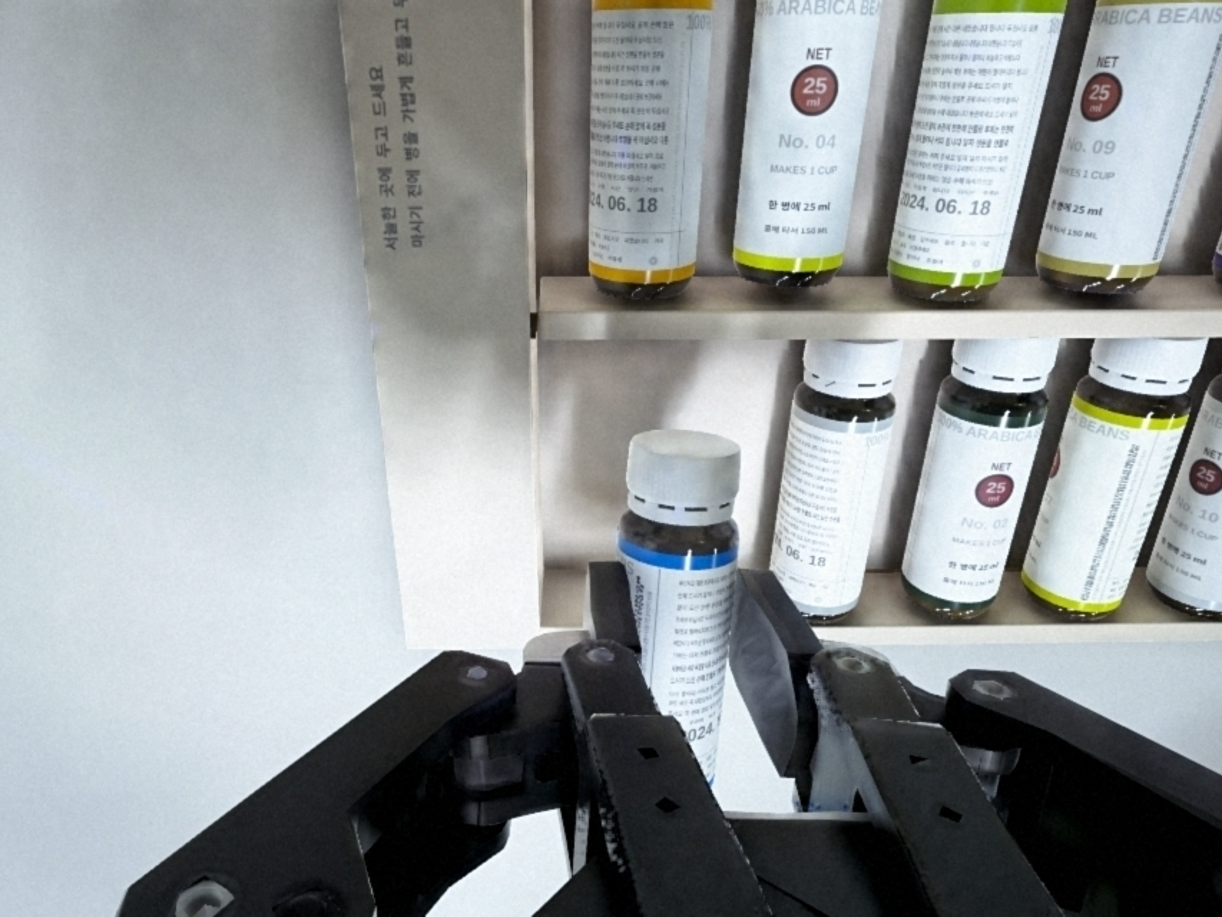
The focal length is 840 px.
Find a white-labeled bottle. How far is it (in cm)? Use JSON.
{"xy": [854, 447], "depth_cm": 19.9}
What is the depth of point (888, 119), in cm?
19.1
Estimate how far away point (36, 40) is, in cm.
18.5
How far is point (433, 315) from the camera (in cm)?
18.4
